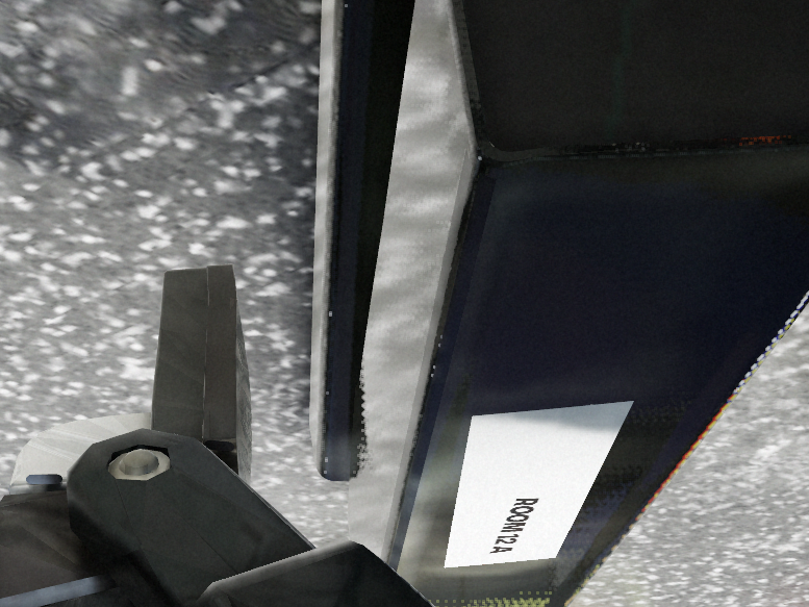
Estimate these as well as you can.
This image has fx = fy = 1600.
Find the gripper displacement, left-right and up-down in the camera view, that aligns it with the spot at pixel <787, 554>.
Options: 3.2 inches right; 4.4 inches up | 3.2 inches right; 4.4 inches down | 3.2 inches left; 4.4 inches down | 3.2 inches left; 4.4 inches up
3.2 inches right; 4.4 inches down
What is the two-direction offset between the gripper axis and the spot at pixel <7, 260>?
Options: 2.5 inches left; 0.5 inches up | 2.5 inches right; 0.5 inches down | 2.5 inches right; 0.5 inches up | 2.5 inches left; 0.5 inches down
2.5 inches left; 0.5 inches down
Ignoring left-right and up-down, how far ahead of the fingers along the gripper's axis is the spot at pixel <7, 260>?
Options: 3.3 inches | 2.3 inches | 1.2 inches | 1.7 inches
1.7 inches
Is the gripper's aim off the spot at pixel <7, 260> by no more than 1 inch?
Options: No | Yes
No
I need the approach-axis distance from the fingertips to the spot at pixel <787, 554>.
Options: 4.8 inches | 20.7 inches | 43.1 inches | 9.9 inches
4.8 inches
